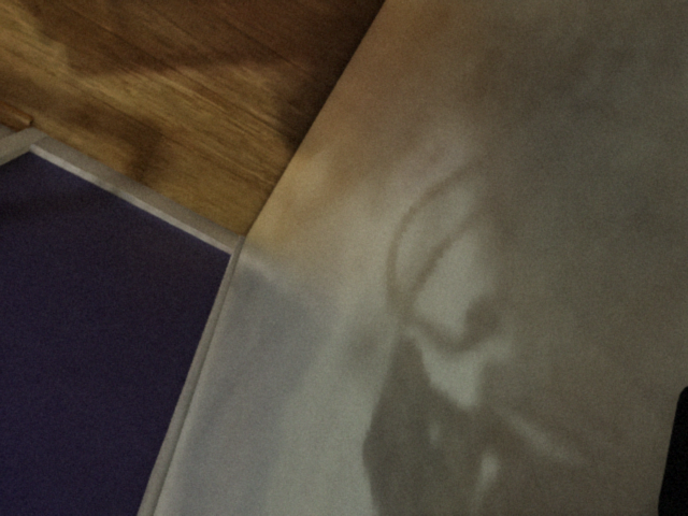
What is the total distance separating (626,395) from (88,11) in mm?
1242

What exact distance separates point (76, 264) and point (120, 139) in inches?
15.69

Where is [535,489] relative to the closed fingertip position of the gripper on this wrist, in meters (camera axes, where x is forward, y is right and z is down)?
(0.060, 0.052, 0.038)

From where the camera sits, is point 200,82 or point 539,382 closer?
point 539,382

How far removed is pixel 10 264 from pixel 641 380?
907 millimetres

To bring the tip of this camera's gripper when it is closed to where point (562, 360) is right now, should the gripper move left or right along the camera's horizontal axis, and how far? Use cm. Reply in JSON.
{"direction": "right", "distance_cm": 6.5}

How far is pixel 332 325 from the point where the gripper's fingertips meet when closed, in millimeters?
282

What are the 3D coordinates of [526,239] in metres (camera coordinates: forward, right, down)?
(0.203, 0.067, -0.007)

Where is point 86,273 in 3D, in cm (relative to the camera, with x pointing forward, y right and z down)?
(91.4, -42.4, 2.6)

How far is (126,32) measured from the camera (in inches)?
44.08

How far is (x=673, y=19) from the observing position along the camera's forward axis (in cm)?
18.8

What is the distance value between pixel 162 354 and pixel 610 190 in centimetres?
78.9

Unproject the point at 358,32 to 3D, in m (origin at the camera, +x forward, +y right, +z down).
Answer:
(1.133, 0.030, -0.460)

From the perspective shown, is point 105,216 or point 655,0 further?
point 105,216

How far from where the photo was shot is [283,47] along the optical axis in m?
1.14

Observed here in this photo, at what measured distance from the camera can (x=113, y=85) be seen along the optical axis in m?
1.16

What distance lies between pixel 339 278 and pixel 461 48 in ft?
0.64

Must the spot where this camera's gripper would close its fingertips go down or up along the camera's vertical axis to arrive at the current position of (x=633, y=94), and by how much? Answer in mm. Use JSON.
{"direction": "up", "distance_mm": 76}

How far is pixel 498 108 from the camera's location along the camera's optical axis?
0.29 m

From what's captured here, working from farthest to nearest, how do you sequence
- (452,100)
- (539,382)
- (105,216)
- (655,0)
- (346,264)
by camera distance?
1. (105,216)
2. (346,264)
3. (452,100)
4. (655,0)
5. (539,382)

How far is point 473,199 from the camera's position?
26.1cm

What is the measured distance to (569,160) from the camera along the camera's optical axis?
20.3 centimetres

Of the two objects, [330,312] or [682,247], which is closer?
[682,247]

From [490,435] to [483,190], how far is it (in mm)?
125

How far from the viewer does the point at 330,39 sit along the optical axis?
1.14 metres

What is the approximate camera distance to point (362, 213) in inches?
17.10

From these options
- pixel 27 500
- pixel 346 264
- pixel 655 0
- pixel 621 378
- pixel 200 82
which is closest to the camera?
pixel 621 378
